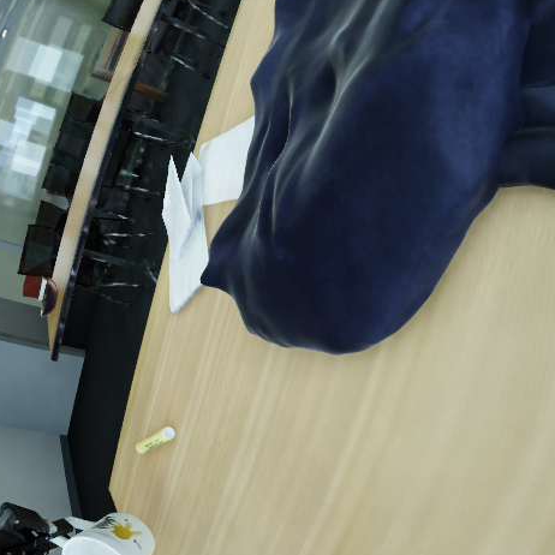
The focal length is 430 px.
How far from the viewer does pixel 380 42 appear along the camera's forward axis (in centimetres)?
24.8

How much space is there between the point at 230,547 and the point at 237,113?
58.1 cm

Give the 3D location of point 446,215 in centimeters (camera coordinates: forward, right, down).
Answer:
(23.0, 9.7, -3.3)

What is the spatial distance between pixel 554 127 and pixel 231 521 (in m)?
0.455

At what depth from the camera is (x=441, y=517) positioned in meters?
0.234

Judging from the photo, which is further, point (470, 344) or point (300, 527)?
point (300, 527)

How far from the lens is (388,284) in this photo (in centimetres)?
25.8

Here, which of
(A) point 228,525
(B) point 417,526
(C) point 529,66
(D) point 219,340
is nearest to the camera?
(C) point 529,66

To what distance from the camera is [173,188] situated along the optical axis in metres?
0.625

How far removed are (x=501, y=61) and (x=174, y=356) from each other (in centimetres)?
55.2

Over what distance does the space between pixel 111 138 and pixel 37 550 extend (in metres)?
1.545

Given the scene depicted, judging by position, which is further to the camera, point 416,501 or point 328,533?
point 328,533

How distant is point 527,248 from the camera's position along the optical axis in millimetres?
227

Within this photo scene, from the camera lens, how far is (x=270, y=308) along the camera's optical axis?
34.5cm

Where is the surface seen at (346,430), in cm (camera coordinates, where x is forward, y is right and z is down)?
(31.9, 5.5, 12.1)

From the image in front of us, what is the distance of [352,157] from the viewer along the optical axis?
0.814ft

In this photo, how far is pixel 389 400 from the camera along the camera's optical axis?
29.3 centimetres
